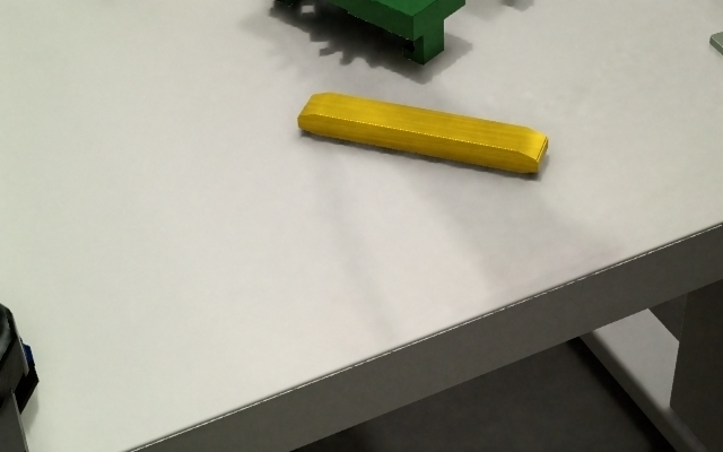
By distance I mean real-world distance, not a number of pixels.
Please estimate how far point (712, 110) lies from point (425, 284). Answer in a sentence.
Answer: It comes to 12.3 cm.
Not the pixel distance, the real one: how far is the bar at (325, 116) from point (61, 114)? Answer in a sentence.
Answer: I'd say 9.2 cm.
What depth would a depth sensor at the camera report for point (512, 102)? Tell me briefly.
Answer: 44.0 cm, roughly.
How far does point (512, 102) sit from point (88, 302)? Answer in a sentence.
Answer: That's roughly 15.5 cm.
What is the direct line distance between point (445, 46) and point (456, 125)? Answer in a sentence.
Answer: That's roughly 5.9 cm.
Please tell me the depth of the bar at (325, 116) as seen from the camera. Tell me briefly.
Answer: About 42.4 cm.
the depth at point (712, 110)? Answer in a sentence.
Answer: It's roughly 43.2 cm from the lens.
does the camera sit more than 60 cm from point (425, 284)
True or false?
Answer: False
